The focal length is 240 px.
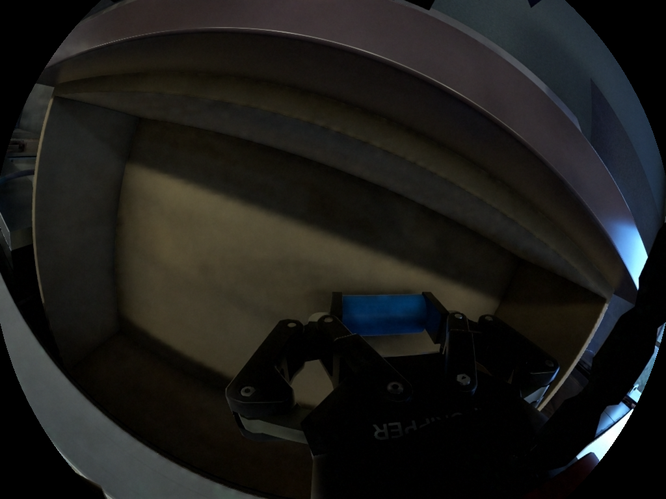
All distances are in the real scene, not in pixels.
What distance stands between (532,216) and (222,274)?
203 mm

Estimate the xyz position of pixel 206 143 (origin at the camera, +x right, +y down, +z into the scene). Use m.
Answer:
(-0.100, -0.084, 0.154)

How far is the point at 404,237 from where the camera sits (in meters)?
0.169

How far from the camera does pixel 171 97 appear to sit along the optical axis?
2.37 inches

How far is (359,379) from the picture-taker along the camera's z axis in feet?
0.246

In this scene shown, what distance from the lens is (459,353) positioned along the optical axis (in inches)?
3.12

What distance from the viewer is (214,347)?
0.648 ft

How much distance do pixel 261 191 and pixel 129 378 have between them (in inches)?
9.70

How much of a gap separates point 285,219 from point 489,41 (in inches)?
52.94

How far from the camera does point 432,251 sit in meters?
0.171

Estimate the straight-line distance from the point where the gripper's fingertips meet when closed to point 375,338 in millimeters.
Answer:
44

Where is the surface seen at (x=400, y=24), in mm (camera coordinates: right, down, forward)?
(13, -44, 29)

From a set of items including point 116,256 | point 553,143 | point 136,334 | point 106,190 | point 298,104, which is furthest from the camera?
point 136,334

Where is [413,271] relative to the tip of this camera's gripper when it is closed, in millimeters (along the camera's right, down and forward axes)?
(28, -21, 7)

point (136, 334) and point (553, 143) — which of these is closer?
point (553, 143)

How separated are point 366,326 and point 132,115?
27.2cm

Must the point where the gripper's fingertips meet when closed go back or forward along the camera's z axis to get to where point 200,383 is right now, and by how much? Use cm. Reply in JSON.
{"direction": "forward", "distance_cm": 4.1}

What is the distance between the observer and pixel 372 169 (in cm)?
10.4

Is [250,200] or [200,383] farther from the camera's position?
[200,383]

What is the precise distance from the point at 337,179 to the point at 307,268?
0.228 ft

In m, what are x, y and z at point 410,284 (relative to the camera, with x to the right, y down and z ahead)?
(0.061, 0.028, 0.177)

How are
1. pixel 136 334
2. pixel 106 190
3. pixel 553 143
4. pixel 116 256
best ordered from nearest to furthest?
pixel 553 143, pixel 106 190, pixel 116 256, pixel 136 334

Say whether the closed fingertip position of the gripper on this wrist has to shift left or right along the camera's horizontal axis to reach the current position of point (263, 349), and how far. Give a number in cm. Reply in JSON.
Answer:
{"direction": "left", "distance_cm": 6.4}

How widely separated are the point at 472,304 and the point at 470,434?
182 millimetres

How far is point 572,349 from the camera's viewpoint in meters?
0.087

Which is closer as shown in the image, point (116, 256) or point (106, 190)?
point (106, 190)

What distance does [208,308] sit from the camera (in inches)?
7.37
